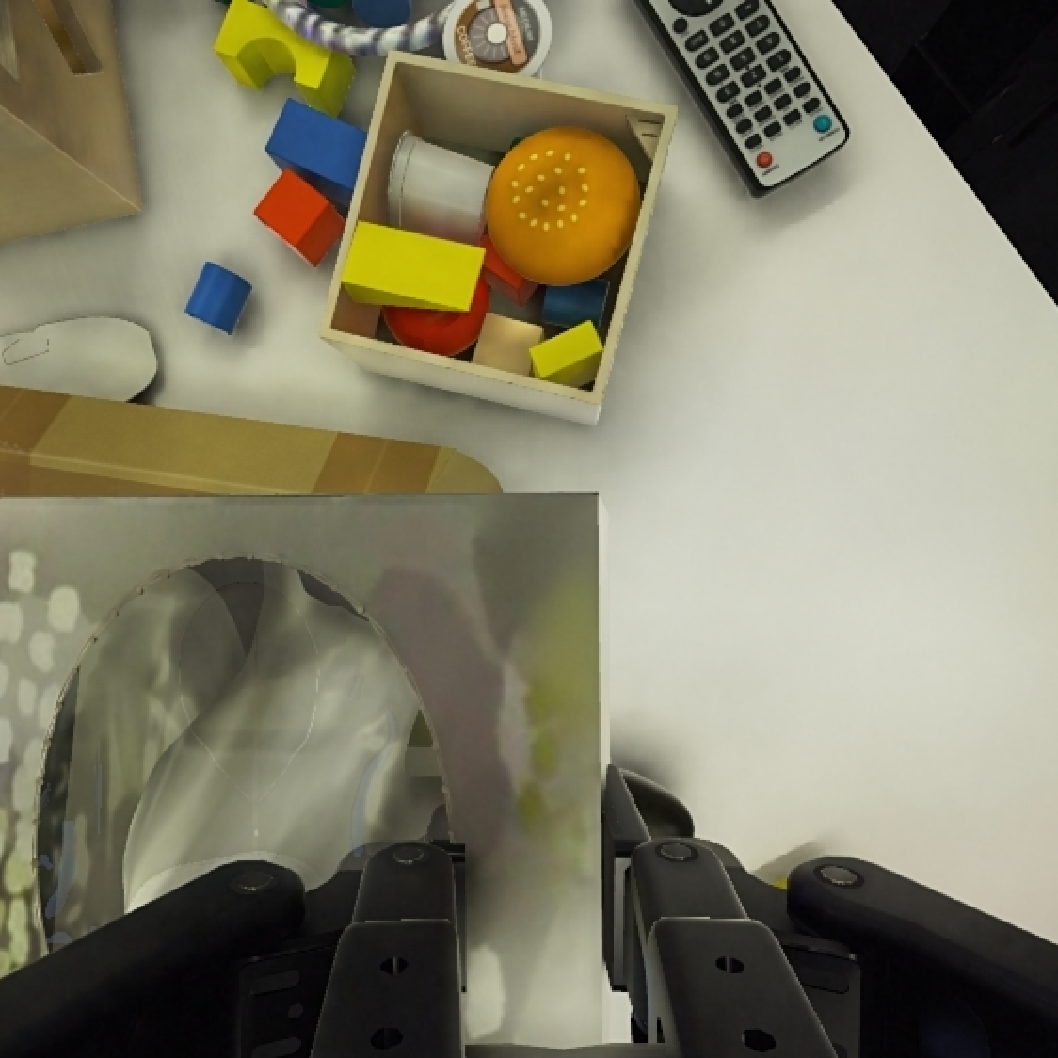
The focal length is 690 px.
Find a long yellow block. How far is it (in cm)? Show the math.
Position in the image: (450, 270)
Endpoints: (346, 259), (475, 287)
Apparent span = sqrt((475 - 346)^2 + (287 - 259)^2) = 132 px
True span: about 6.0 cm
Depth = focal length * true span / apparent span = 690 * 6.0 / 132 = 31.4 cm
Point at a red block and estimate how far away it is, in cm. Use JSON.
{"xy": [281, 206], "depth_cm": 34.8}
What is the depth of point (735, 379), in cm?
35.4
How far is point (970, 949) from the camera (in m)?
0.070
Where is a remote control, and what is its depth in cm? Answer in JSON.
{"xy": [763, 136], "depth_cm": 33.0}
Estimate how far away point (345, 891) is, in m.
0.093
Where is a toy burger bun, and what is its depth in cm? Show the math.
Position in the image: (560, 223)
Endpoints: (506, 263), (619, 150)
Apparent span = sqrt((619 - 506)^2 + (263 - 150)^2) = 160 px
True span: about 7.0 cm
Depth = focal length * true span / apparent span = 690 * 7.0 / 160 = 30.2 cm
